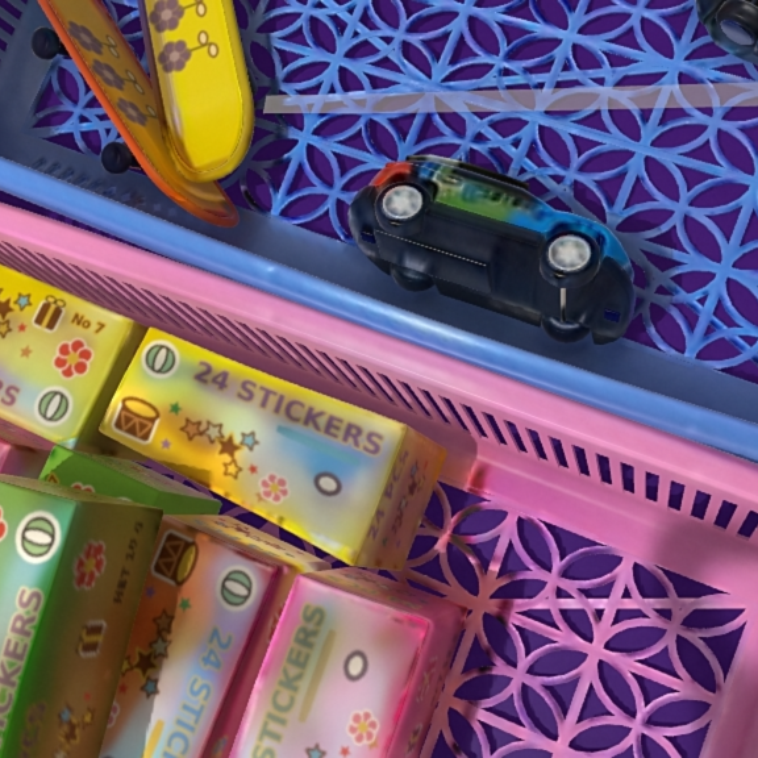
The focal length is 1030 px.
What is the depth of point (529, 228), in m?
0.214
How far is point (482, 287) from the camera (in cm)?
23.1
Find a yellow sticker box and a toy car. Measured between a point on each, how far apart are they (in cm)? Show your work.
Yellow sticker box: at (320, 440), depth: about 21.3 cm
Toy car: at (407, 229), depth: about 22.2 cm
Gap in the image plane: about 4.8 cm
Depth gap = 22.2 - 21.3 = 0.9 cm
Total distance = sqrt(gap in the image plane^2 + depth gap^2) = sqrt(4.8^2 + 0.9^2) = 4.9 cm
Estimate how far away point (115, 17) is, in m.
0.285
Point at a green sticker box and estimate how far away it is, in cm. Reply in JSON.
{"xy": [25, 650], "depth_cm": 18.3}
